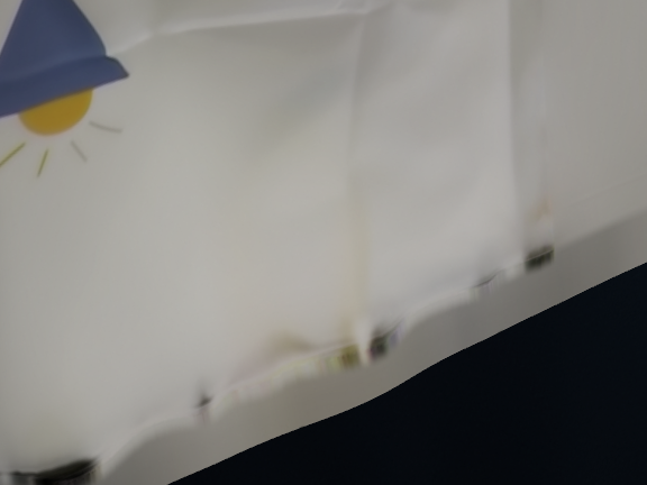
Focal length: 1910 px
Pixel (375, 399) to pixel (280, 439), how far in feet? Tell me briefly.
0.3 ft

Need depth of pixel (621, 483) from the camera. Report lengths in feet. Tell me briefly.
The camera is 6.3 ft from pixel (621, 483).

Say the depth of pixel (411, 392). Report lengths in feet. Tell me briefly.
5.5 ft or so.

Find the depth of pixel (375, 399). Report lengths in feet. Tell me briefly.
Its depth is about 5.4 ft.

From where this photo was taken, how far away is pixel (307, 428) in feet? Tell me briefly.
5.3 ft, roughly.

distance camera pixel (618, 290)
Report lengths in feet. Tell me briefly.
The depth is 5.9 ft.

What depth would a depth sensor at the camera report for pixel (280, 439) in feet? Tell me briefly.
Maybe 5.2 ft.

